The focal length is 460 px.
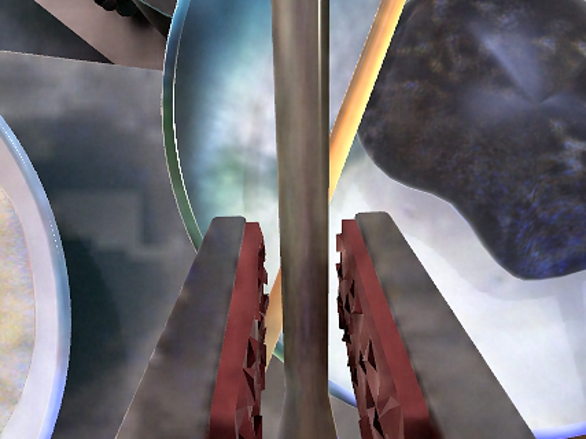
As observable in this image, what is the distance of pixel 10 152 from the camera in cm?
15.9

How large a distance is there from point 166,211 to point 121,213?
0.02 metres

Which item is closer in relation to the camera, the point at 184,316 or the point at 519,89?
the point at 184,316

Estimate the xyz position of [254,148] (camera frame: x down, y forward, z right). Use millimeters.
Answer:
(-29, 188, -16)

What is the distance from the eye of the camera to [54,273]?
0.521 ft

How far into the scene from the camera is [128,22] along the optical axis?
102.2 cm

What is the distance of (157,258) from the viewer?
0.24 metres

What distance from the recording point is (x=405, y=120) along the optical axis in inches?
7.12

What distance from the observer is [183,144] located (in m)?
0.16

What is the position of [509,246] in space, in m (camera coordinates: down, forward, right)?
(0.010, 0.175, 0.081)

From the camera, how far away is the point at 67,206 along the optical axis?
0.780ft

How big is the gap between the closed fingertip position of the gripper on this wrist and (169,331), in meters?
0.03

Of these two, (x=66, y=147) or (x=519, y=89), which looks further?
(x=66, y=147)

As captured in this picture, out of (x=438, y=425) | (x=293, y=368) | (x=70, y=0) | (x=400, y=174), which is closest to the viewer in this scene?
(x=438, y=425)

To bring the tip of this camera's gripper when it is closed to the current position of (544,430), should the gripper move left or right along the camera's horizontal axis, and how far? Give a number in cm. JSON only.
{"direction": "right", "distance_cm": 8.3}

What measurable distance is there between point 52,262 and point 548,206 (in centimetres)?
17.8

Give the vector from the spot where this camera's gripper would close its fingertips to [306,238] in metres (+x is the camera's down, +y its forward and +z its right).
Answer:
(-0.005, -0.018, 0.000)

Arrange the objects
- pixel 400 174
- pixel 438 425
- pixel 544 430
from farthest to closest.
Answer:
1. pixel 400 174
2. pixel 544 430
3. pixel 438 425

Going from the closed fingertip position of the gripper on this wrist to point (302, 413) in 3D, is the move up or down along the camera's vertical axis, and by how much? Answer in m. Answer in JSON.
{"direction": "down", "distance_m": 0.018}

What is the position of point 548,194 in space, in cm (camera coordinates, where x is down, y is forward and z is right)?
(-0.9, 16.7, 9.1)

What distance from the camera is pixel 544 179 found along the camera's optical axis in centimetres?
16.7

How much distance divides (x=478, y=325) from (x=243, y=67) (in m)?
0.14

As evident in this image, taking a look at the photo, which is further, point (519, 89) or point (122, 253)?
point (122, 253)

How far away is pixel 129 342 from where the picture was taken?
23.8 centimetres

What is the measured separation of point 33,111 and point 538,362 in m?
0.26

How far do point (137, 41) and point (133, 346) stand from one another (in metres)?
0.95

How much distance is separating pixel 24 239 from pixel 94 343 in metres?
0.08
